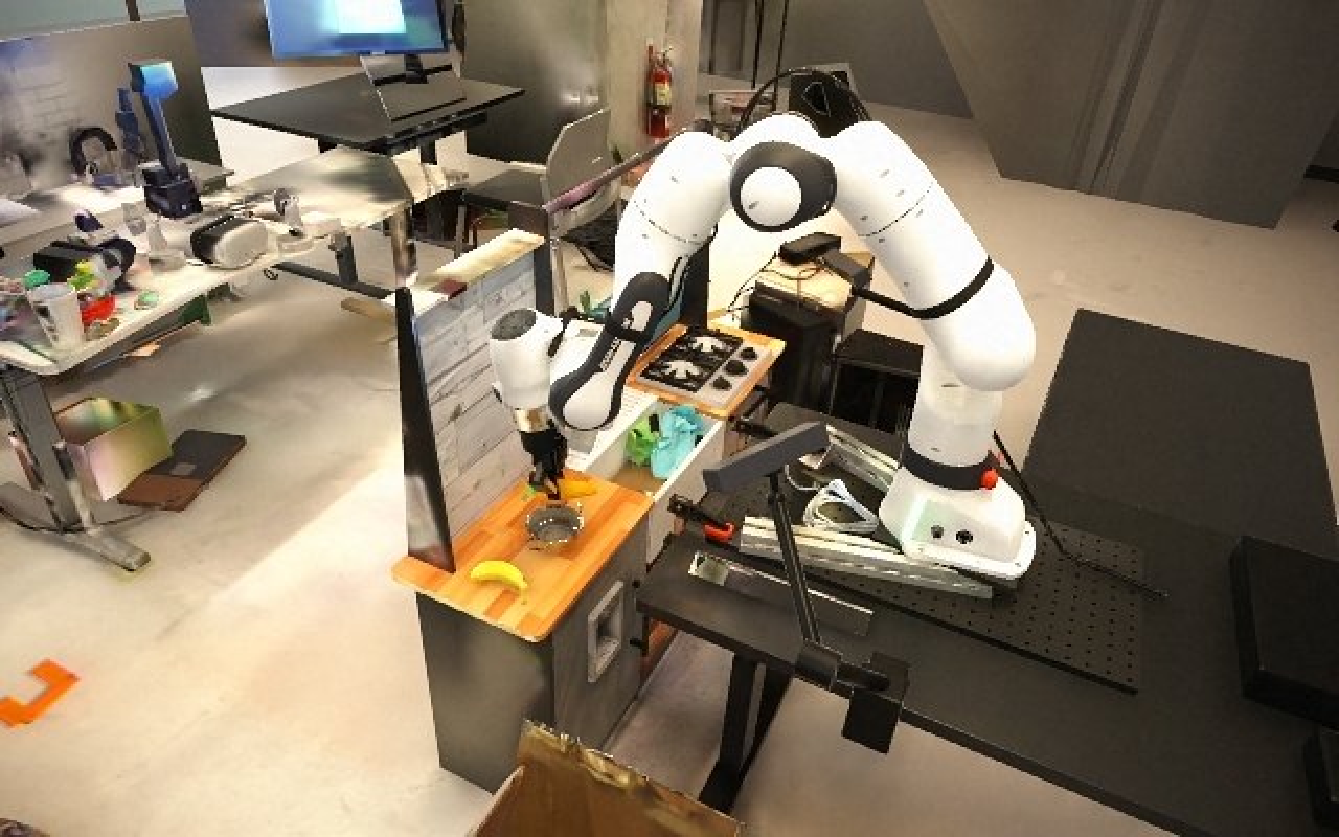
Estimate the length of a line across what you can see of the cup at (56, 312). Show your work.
Physical size ≈ 14.5 cm
Edge pixels: (47, 285), (69, 349)
Apparent size = √((69 − 47)² + (349 − 285)²) = 68 px
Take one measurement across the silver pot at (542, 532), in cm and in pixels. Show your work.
Physical size ≈ 10.1 cm
Edge pixels: (525, 526), (583, 526)
Apparent size = 583 − 525 = 58 px
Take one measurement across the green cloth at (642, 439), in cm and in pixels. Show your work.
Physical size ≈ 12.0 cm
Edge pixels: (633, 460), (656, 410)
Apparent size = √((656 − 633)² + (460 − 410)²) = 55 px
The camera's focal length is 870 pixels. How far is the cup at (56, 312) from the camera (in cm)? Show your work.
Distance from the camera = focal length × physical size ÷ apparent size = 870 × 14.5 ÷ 68 = 185.5 cm
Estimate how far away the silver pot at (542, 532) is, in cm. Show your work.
Distance from the camera = focal length × physical size ÷ apparent size = 870 × 10.1 ÷ 58 = 151.5 cm
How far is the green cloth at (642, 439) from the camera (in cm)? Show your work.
Distance from the camera = focal length × physical size ÷ apparent size = 870 × 12.0 ÷ 55 = 189.8 cm
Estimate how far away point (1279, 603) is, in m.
1.196
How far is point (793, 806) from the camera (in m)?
1.741
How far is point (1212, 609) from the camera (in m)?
1.261
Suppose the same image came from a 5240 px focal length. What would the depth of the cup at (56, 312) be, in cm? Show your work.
Distance from the camera = focal length × physical size ÷ apparent size = 5240 × 14.5 ÷ 68 = 1117.4 cm
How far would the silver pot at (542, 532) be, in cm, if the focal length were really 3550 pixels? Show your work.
Distance from the camera = focal length × physical size ÷ apparent size = 3550 × 10.1 ÷ 58 = 618.2 cm
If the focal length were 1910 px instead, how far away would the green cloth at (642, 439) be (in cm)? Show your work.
Distance from the camera = focal length × physical size ÷ apparent size = 1910 × 12.0 ÷ 55 = 416.7 cm
